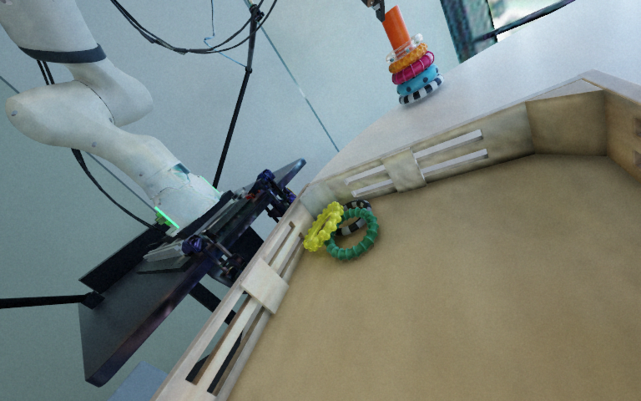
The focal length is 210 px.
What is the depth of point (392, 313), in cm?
14.8
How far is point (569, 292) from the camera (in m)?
0.106
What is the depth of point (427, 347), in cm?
12.1
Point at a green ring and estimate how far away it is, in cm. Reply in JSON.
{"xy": [359, 249], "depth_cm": 20.7}
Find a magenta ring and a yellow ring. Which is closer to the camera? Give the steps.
Magenta ring: at (413, 72), depth ≈ 47.5 cm
Yellow ring: at (311, 242), depth ≈ 24.2 cm
Compare the depths: 24.2 < 47.5
Closer: yellow ring
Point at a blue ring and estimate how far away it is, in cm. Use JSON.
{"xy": [418, 83], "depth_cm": 48.4}
